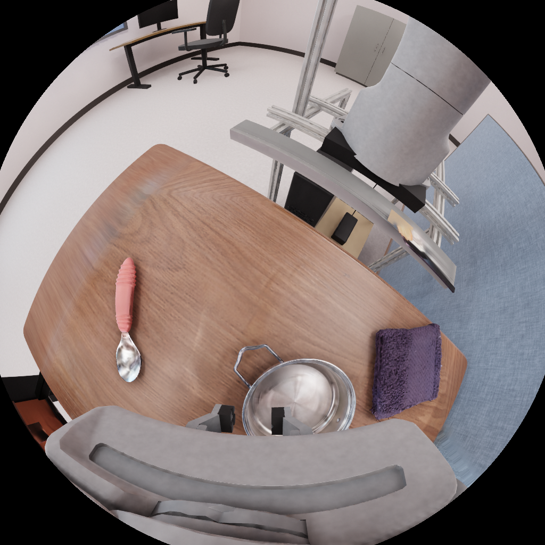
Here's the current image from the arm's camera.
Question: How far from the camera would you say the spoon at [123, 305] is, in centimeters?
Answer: The depth is 15.7 cm.

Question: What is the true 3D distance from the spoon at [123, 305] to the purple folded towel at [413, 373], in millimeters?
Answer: Just about 318 mm.

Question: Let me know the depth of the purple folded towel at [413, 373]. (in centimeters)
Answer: The camera is 16.8 cm from the purple folded towel at [413, 373].

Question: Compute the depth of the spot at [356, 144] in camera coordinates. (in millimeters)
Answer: Roughly 215 mm from the viewpoint.

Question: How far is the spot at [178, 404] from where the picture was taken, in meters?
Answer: Its depth is about 0.152 m.

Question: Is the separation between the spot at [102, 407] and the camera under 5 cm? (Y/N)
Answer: N

